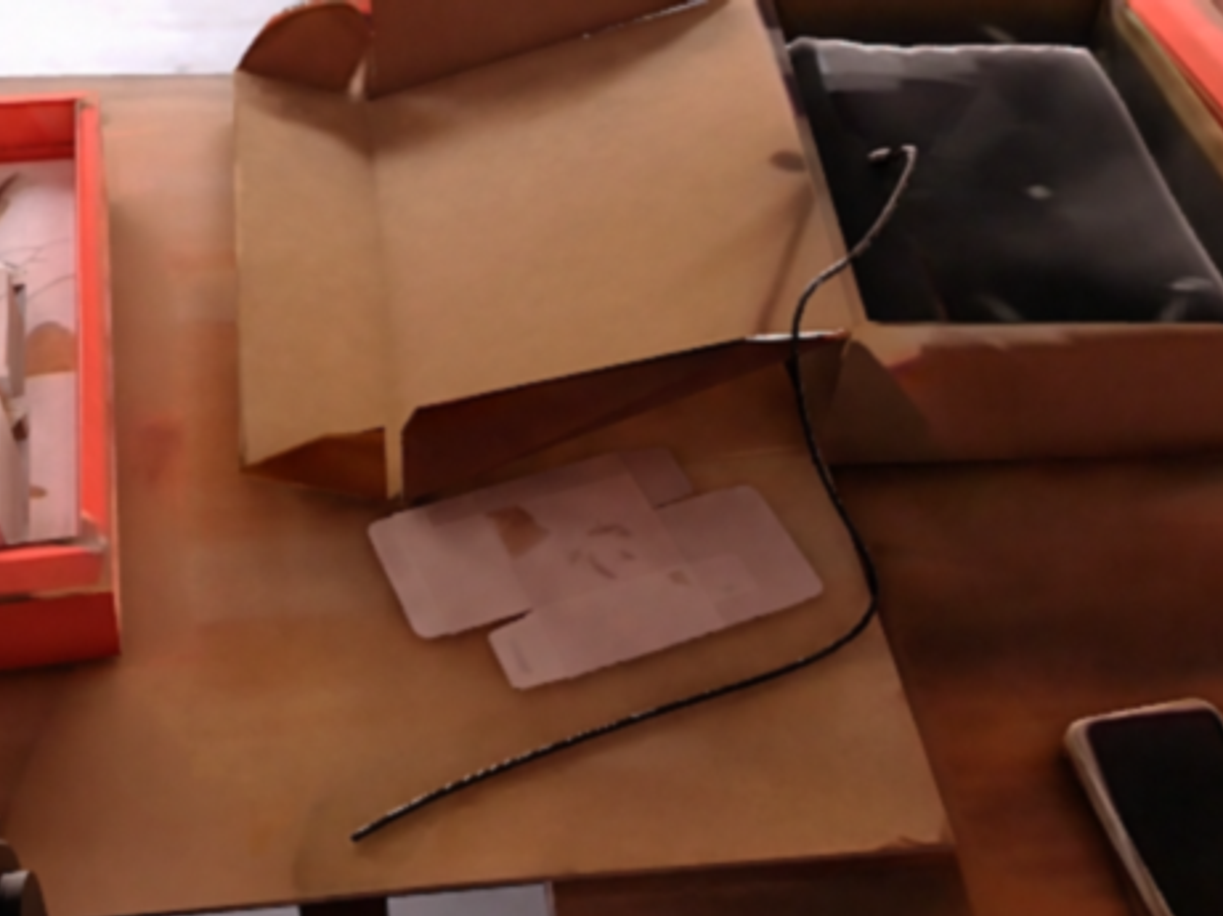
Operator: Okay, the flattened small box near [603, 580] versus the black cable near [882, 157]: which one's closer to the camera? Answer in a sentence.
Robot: It's the flattened small box.
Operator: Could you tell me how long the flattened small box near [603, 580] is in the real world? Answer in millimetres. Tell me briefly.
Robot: Best guess, 194 mm.
